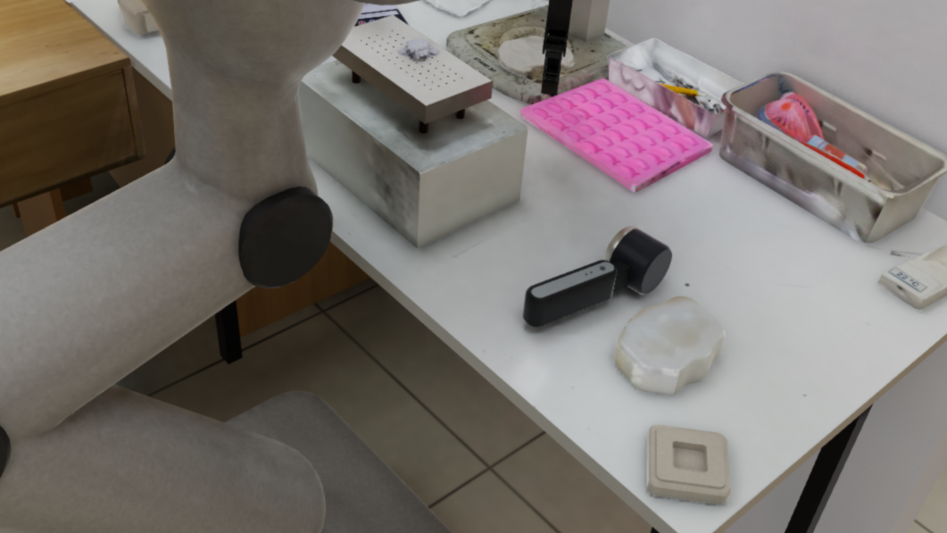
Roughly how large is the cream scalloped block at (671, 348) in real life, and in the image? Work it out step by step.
Physical span ≈ 8.8 cm
Opposite edges: (636, 313), (702, 379)
Apparent span = √((702 - 636)² + (379 - 313)²) = 93 px
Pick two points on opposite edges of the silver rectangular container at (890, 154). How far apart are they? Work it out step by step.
Physical span ≈ 25.7 cm
Opposite edges: (723, 103), (921, 207)
Apparent span = √((921 - 723)² + (207 - 103)²) = 224 px
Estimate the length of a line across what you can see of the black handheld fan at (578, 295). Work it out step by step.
Physical span ≈ 16.3 cm
Opposite edges: (531, 325), (663, 243)
Apparent span = √((663 - 531)² + (325 - 243)²) = 155 px
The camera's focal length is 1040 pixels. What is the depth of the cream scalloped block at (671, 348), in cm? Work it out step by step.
Distance from the camera = focal length × physical span / apparent span = 1040 × 8.8 / 93 = 98.4 cm
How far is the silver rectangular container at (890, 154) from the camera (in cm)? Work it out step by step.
Distance from the camera = focal length × physical span / apparent span = 1040 × 25.7 / 224 = 119.3 cm
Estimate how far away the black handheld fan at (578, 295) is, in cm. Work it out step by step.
Distance from the camera = focal length × physical span / apparent span = 1040 × 16.3 / 155 = 109.4 cm
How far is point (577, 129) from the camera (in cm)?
129.2
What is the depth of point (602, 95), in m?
1.36
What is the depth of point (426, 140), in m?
1.08
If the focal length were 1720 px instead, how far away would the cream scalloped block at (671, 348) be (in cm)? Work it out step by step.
Distance from the camera = focal length × physical span / apparent span = 1720 × 8.8 / 93 = 162.8 cm
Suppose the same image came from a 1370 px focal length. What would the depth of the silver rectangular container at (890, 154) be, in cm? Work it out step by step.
Distance from the camera = focal length × physical span / apparent span = 1370 × 25.7 / 224 = 157.2 cm
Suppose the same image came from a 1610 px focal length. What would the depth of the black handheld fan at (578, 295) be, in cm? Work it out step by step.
Distance from the camera = focal length × physical span / apparent span = 1610 × 16.3 / 155 = 169.3 cm
